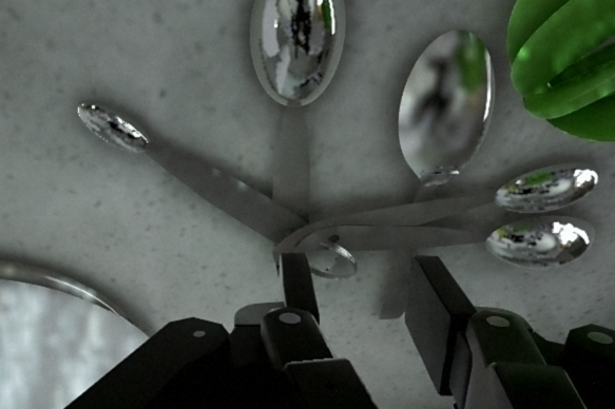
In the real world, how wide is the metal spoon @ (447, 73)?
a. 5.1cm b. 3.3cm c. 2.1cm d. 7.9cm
b.
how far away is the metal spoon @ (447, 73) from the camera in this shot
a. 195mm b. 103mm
a.
